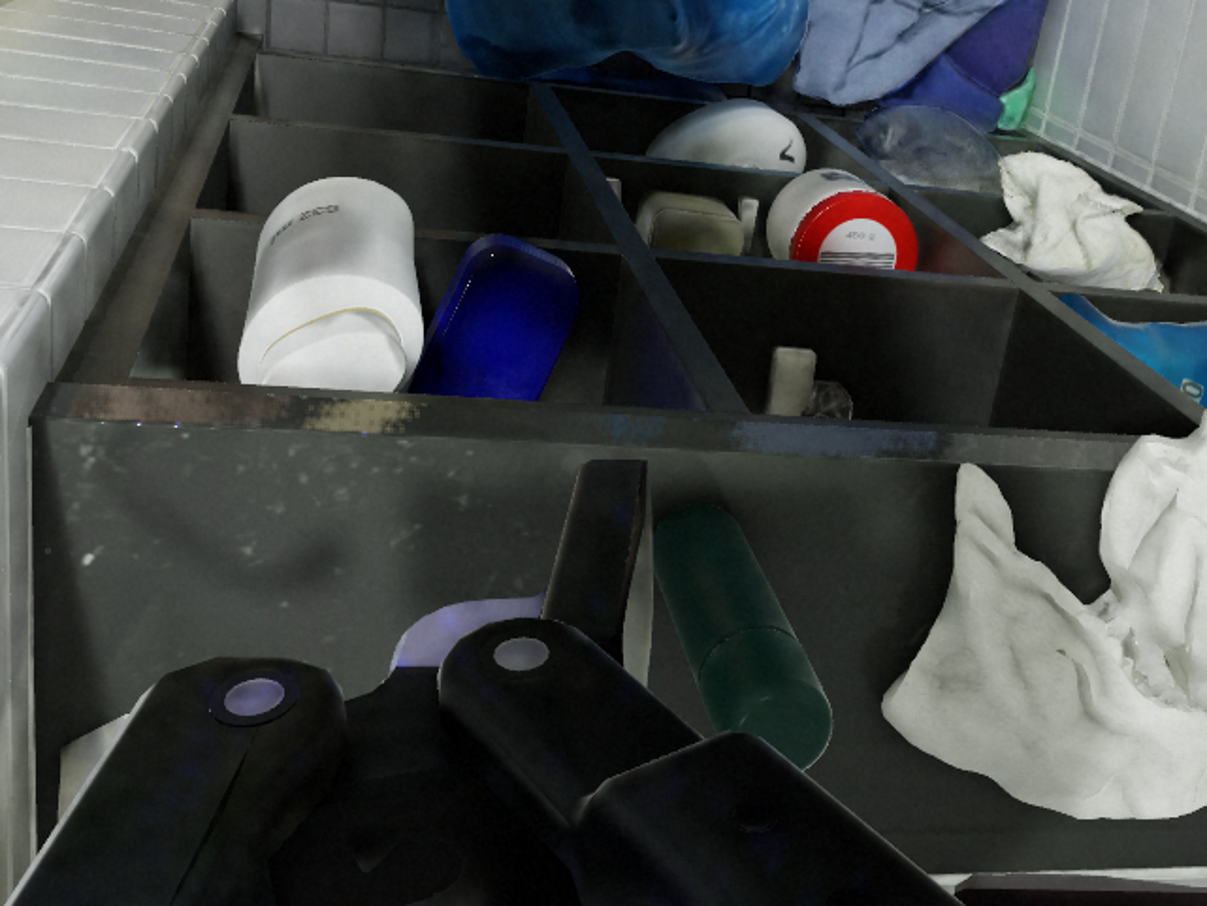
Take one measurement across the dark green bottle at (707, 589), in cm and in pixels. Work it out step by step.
Actual span: about 3.7 cm
Opposite edges: (668, 606), (760, 567)
Span in the image = sqrt((760 - 668)^2 + (606 - 567)^2) = 100 px
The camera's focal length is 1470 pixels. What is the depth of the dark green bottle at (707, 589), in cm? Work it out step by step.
Distance from the camera = focal length * actual span / span in the image = 1470 * 3.7 / 100 = 54.4 cm
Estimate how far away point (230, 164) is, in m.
1.02
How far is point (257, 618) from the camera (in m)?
0.56
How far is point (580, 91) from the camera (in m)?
1.34
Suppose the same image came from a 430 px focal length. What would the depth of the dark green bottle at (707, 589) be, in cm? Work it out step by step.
Distance from the camera = focal length * actual span / span in the image = 430 * 3.7 / 100 = 15.9 cm
